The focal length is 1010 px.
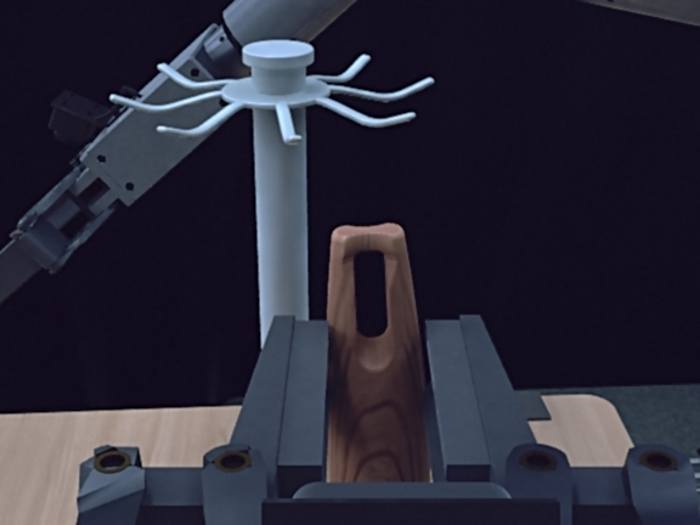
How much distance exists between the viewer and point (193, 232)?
176.4cm

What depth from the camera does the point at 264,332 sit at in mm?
397

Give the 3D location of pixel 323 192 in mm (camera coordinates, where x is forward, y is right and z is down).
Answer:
(1764, -45, -122)

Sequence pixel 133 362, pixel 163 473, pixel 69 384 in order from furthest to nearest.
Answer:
pixel 69 384
pixel 133 362
pixel 163 473

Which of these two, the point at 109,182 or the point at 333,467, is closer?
the point at 333,467

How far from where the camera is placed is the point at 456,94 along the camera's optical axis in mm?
1627

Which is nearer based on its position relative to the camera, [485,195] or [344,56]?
[344,56]

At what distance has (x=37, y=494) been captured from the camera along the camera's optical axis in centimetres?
80.3

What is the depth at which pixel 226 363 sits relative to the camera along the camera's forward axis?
2.006 metres

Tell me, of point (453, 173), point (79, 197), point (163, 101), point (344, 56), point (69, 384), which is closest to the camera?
point (163, 101)

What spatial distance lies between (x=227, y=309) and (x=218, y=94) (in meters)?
1.559

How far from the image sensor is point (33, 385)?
6.578ft

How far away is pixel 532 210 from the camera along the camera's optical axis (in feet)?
5.965

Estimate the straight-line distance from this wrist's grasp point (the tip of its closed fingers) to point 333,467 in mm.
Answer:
27

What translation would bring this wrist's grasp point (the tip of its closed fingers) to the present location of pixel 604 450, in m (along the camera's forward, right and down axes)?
(0.623, 0.207, 0.134)

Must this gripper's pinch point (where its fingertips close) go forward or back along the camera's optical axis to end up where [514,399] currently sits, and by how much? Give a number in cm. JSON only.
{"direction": "back", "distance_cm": 3.5}

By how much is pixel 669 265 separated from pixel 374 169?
1.989ft

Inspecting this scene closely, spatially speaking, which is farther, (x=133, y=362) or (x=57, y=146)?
(x=133, y=362)

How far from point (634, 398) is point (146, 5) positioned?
125.9 cm

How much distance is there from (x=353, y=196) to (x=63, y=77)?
0.512 metres

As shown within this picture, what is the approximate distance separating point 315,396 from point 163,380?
179.0 cm

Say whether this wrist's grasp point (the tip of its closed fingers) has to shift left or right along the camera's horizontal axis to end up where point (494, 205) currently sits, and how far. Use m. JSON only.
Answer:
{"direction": "right", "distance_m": 0.252}

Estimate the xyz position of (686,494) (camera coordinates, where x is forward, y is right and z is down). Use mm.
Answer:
(156, 52, 36)

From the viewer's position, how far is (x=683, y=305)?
1982 millimetres

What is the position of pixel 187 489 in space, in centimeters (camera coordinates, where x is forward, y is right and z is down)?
(16.3, -2.6, 3.6)

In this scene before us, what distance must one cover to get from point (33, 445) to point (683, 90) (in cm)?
123.5

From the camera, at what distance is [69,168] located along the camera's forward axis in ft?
5.522
